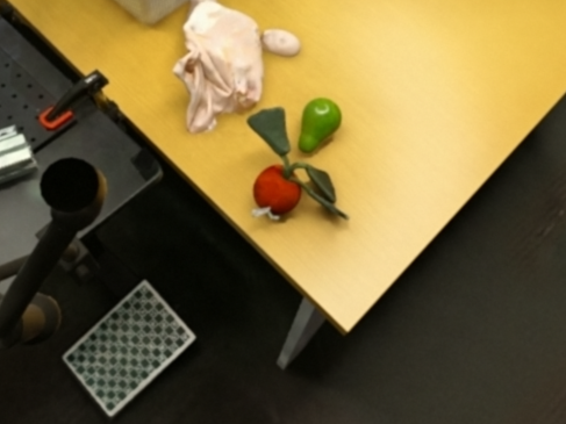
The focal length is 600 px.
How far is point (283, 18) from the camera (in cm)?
113.1
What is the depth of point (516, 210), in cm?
187.3
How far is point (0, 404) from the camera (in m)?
1.410
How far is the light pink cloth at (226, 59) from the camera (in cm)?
100.6
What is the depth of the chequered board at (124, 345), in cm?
148.2
